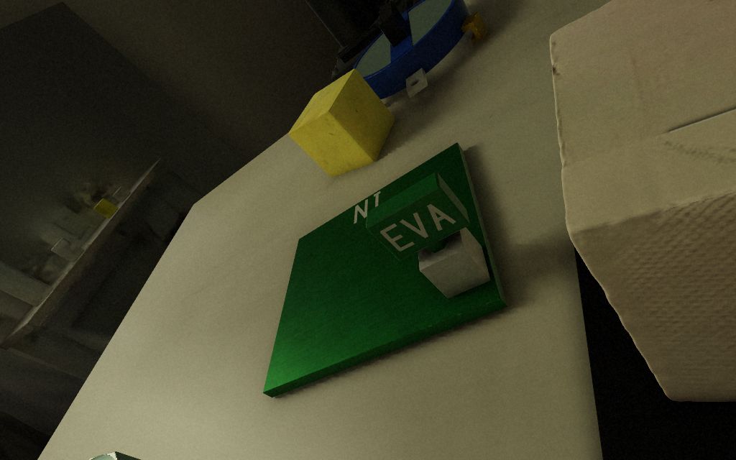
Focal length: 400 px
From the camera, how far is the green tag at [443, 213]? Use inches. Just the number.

6.2

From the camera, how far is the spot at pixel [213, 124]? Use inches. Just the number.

72.1

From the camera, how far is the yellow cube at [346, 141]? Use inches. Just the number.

13.3

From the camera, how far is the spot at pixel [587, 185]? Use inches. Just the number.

2.9

